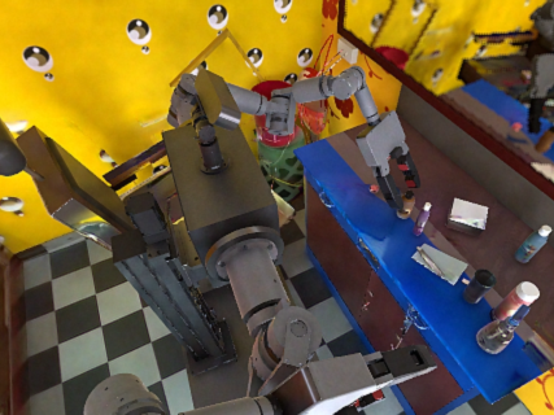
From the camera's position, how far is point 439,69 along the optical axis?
136.9 cm

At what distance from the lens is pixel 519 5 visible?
1.01 metres

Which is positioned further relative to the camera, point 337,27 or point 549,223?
point 337,27

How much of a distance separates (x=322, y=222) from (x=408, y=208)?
54.1 centimetres

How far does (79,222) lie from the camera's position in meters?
1.14

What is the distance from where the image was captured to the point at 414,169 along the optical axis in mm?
1248

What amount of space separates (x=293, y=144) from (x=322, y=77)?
1097mm

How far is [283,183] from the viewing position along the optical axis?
2.39 m

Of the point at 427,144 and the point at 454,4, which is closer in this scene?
the point at 454,4

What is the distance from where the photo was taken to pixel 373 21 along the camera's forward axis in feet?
5.31

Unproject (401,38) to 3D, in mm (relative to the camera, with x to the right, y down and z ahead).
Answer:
(526, -714, 1493)

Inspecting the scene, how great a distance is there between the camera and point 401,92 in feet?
5.30

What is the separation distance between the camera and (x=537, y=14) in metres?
0.97

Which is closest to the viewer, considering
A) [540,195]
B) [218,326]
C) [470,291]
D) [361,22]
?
[470,291]

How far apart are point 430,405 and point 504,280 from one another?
0.61m

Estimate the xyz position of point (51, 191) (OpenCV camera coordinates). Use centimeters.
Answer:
(-67.7, -4.9, 111.2)

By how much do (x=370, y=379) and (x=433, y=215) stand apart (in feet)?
3.23
